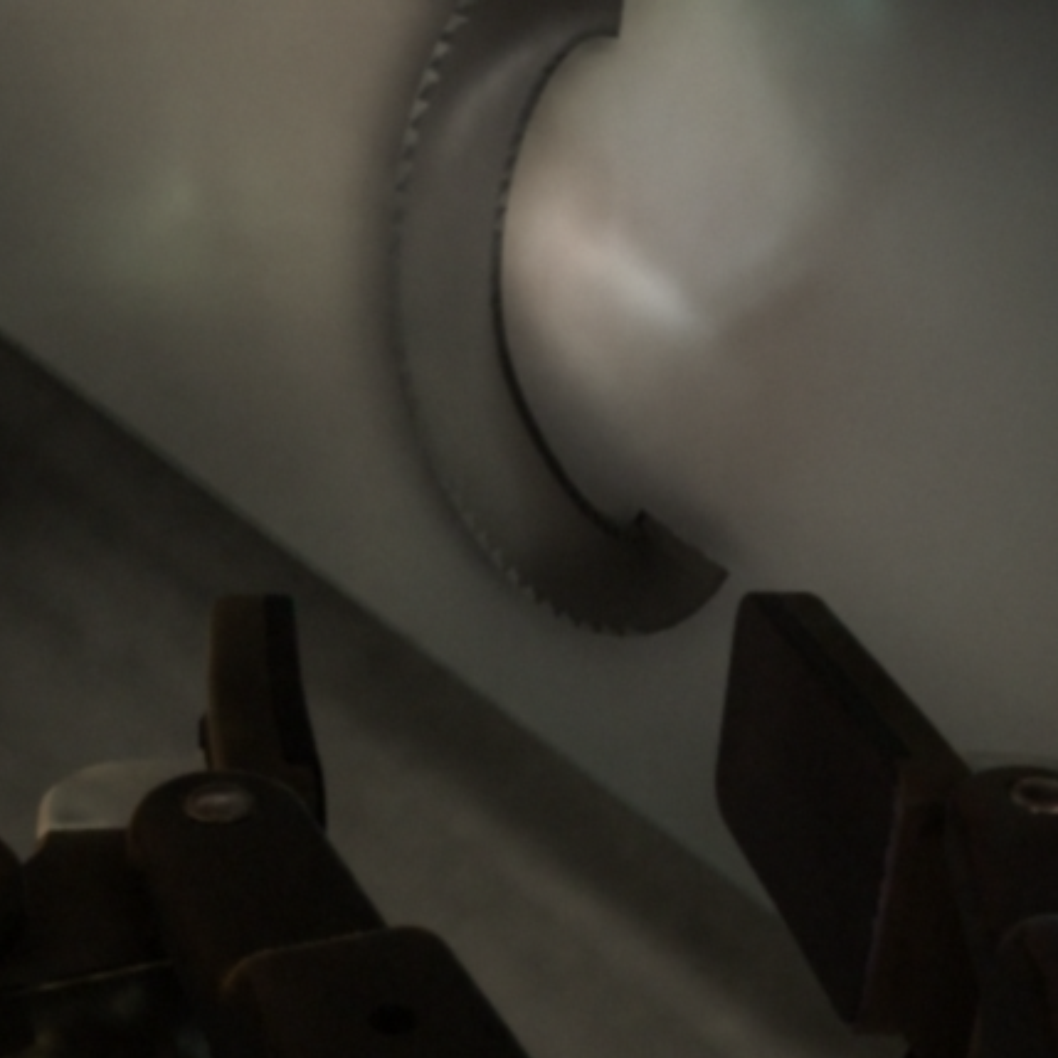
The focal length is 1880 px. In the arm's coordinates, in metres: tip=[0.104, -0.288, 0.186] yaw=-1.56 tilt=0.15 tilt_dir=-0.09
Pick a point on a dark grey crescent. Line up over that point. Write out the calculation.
Dark grey crescent: at (479, 97)
Where the gripper would land: (374, 478)
Offset right in the picture ≈ 0.012 m
Offset up in the picture ≈ 0.053 m
Picture right, in the arm's axes = (cos(yaw), sin(yaw)) = (cos(-1.56), sin(-1.56)) = (0.011, -1.000)
Picture up, in the arm's axes = (-sin(yaw), cos(yaw)) = (1.000, 0.011)
Move = offset right × picture right + offset up × picture up = 0.012 × (0.011, -1.000) + 0.053 × (1.000, 0.011) = (0.053, -0.011) m
Target = tip + move = (0.104, -0.288) + (0.053, -0.011) = (0.157, -0.299) m
Distance to move = √(0.053² + (-0.011)²) = 0.054 m
Already lined up (within 0.02 m)? 0.054 ≥ 0.02, so no
